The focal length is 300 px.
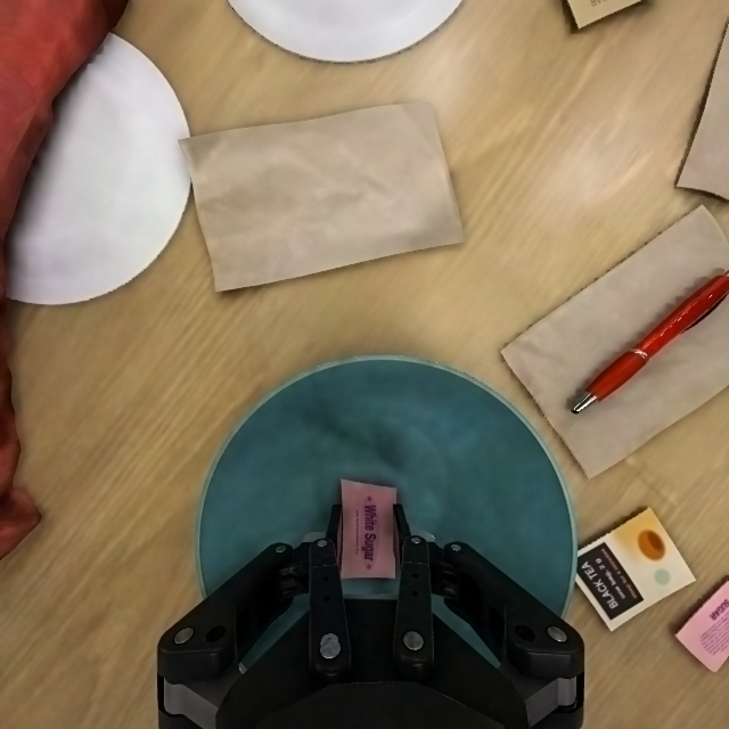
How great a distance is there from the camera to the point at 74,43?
6.95 inches

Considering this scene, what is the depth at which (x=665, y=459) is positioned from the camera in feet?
0.651

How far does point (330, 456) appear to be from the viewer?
196 millimetres

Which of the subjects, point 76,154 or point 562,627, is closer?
point 562,627

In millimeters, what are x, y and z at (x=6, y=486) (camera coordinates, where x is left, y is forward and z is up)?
(241, 199, -83)

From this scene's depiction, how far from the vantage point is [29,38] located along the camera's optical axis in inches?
6.34

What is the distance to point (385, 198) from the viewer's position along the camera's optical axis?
0.196 meters

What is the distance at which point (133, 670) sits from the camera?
0.662 feet

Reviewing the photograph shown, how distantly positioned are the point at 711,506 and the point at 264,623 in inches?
11.24

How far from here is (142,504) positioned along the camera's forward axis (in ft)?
0.661

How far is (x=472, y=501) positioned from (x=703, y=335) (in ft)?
0.619

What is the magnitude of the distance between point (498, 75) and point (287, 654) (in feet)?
1.062

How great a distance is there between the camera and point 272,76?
0.199 meters

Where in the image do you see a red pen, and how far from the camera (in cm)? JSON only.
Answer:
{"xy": [601, 387], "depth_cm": 18.3}

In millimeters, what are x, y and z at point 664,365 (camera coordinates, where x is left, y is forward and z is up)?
(-200, 196, 0)

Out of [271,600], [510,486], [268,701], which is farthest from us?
[510,486]

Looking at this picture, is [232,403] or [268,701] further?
[232,403]

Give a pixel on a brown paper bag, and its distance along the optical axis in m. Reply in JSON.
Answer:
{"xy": [342, 178], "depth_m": 0.196}

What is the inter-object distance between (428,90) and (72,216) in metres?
0.248

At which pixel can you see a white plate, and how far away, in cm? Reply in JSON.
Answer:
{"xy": [116, 198], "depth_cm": 19.0}
